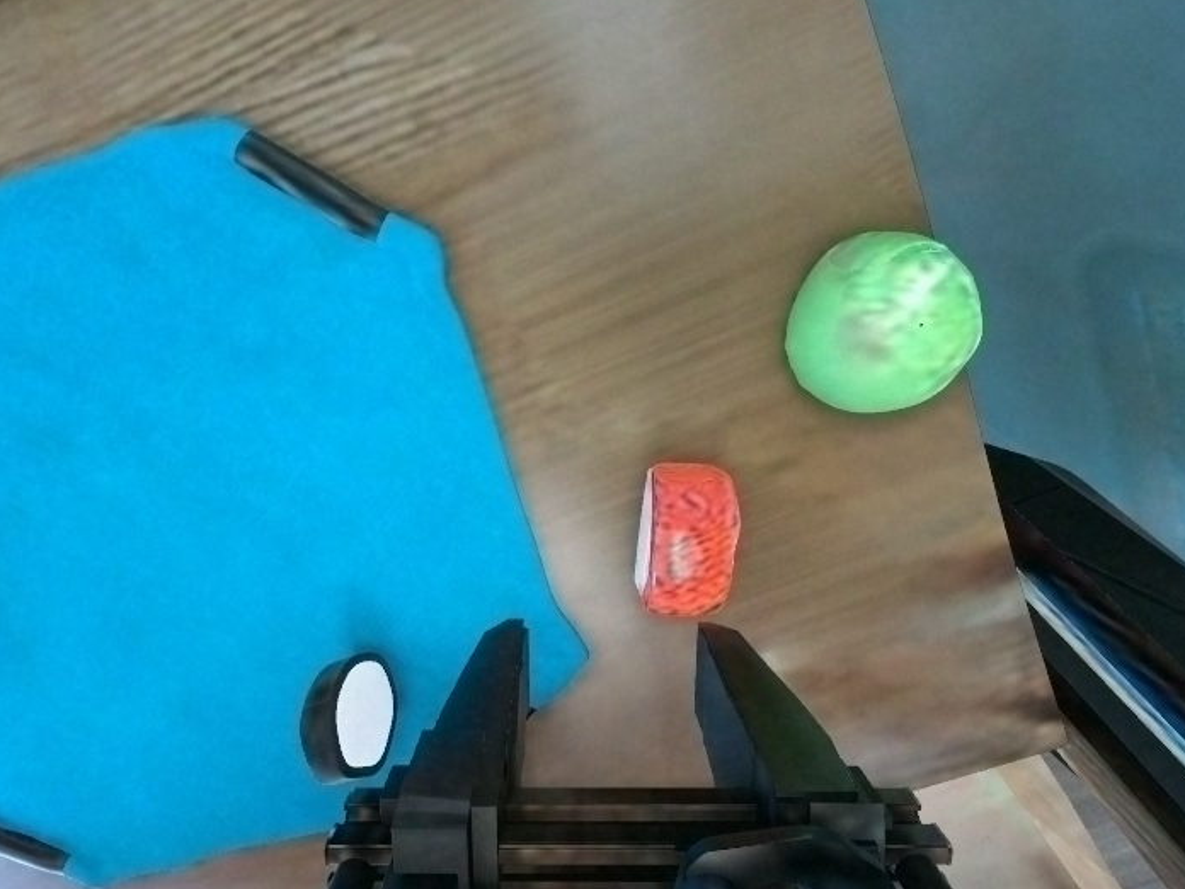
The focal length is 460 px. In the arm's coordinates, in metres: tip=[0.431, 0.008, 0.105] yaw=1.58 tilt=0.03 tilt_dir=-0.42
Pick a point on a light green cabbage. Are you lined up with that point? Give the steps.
Light green cabbage: pixel (887, 312)
Spot straight below the gripper: (595, 540)
Offset right in the image ≈ 0.090 m
Offset up in the image ≈ 0.091 m
Image right, in the arm's axes = (cos(yaw), sin(yaw)) = (cos(1.58), sin(1.58)) = (-0.009, 1.000)
Image up, in the arm's axes = (-sin(yaw), cos(yaw)) = (-1.000, -0.009)
Move = offset right × image right + offset up × image up = 0.090 × (-0.009, 1.000) + 0.091 × (-1.000, -0.009) = (-0.092, 0.089) m
New position = tip + move = (0.431, 0.008) + (-0.092, 0.089) = (0.339, 0.097) m
Distance to move = √((-0.092)² + 0.089²) = 0.128 m
Lined up (within 0.02 m)? 0.128 ≥ 0.02, so no
